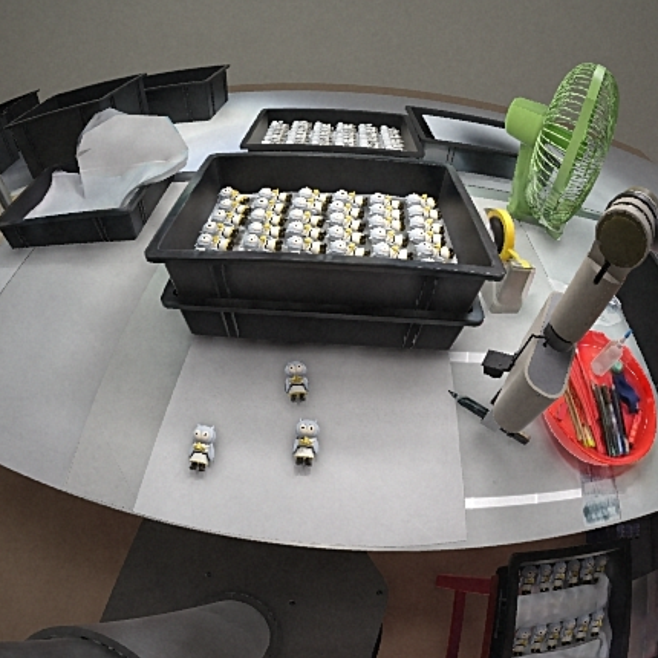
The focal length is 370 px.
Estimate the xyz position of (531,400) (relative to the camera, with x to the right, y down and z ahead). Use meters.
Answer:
(0.190, 0.067, 0.304)

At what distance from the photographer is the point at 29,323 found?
1.795 feet

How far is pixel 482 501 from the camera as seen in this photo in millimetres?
412

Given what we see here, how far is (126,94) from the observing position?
0.867m

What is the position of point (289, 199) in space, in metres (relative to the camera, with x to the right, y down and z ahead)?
(-0.066, -0.226, 0.614)

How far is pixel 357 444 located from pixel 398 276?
0.218 meters

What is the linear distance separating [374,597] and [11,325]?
93.8 centimetres

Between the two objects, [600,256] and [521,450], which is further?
[521,450]

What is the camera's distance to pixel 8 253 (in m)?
0.682

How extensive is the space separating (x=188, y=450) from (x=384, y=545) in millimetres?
272

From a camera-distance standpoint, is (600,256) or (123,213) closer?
(600,256)

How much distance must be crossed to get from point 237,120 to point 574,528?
57.05 inches

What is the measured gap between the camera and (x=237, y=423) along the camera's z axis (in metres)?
0.467

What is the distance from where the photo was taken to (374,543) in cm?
37.8

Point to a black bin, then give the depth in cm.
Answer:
(496, 652), 43.6 cm

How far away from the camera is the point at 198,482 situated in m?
0.411

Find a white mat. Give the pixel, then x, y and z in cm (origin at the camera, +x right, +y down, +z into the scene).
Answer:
[401,452], at (9.6, 15.9, 45.2)

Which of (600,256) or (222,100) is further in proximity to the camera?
(222,100)

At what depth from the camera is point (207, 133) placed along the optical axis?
1.073 m

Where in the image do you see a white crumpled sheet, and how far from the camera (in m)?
(159, 150), 0.689 m
